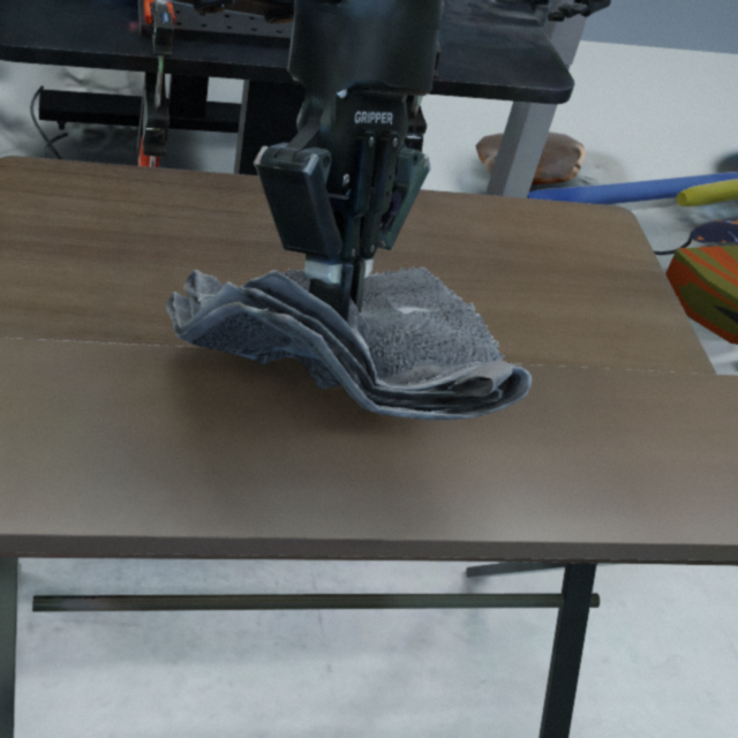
Please compare pixel (263,85) and the grey cloth at (423,369) and say which is nearer to the camera.

the grey cloth at (423,369)

What's the camera's distance to pixel (537,255)? Measure in centimetres.

107.6 cm

Estimate depth: pixel (219,140). Measure in centimetres.

243.8 cm

